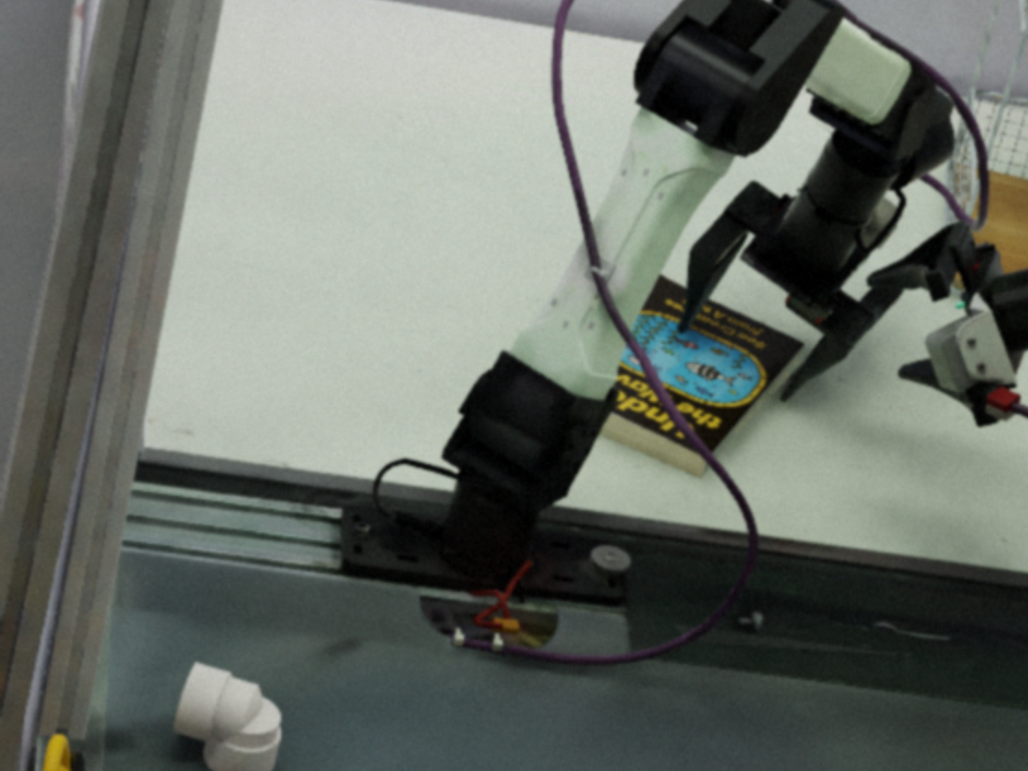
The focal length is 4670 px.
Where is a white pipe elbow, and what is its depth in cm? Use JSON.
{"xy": [211, 710], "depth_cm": 296.4}
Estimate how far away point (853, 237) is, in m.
3.48
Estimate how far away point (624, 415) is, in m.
3.43
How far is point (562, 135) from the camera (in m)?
3.19
